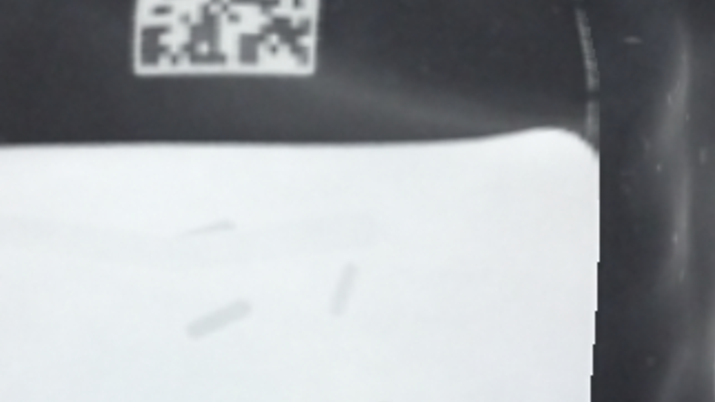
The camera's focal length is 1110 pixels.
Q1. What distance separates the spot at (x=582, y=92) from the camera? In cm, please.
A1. 7.8 centimeters.

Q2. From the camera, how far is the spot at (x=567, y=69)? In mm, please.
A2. 80 millimeters.

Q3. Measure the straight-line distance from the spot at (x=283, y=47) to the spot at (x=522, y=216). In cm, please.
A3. 2.1 centimeters.

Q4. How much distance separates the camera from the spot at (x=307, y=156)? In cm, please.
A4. 8.0 centimeters.

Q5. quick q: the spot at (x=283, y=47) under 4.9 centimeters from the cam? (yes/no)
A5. No.

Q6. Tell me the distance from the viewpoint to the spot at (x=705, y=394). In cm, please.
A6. 9.7 centimeters.

